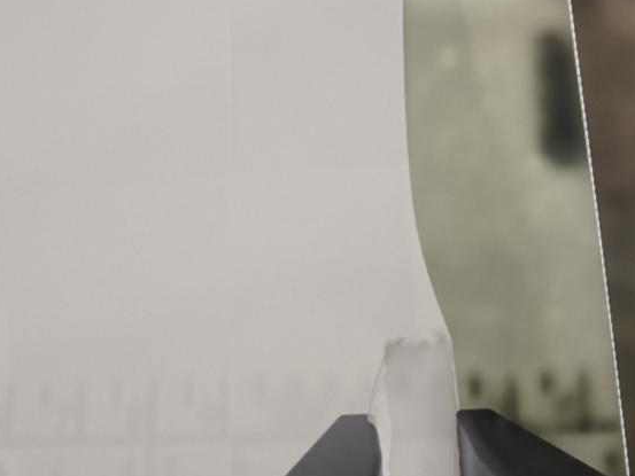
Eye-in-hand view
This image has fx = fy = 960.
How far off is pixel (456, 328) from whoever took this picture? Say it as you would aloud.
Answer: One hundred thirty-six millimetres
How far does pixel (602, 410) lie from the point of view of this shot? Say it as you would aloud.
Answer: One hundred thirty-three millimetres
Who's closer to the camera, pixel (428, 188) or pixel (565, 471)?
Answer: Pixel (565, 471)
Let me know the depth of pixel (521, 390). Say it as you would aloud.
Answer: One hundred thirty-four millimetres
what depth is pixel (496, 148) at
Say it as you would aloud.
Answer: One hundred forty millimetres
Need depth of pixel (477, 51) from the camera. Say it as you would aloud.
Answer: One hundred forty-three millimetres
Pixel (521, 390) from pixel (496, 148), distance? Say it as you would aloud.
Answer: Thirty-five millimetres
